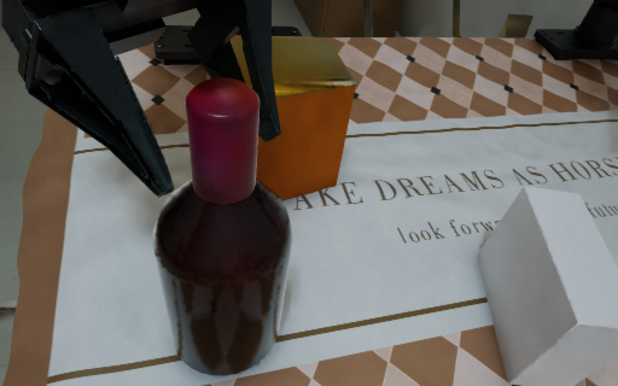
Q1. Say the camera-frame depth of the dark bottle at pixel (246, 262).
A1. 23.3 centimetres.

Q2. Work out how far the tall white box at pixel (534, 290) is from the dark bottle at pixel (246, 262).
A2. 21.8 centimetres.

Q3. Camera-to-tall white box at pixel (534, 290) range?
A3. 32.7 centimetres.

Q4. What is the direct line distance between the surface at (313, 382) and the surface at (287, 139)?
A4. 19.4 centimetres.

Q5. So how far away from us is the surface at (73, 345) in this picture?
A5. 31.5 centimetres.

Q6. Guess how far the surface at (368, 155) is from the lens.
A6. 51.1 centimetres.

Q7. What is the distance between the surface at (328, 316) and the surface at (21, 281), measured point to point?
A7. 24.1 centimetres.

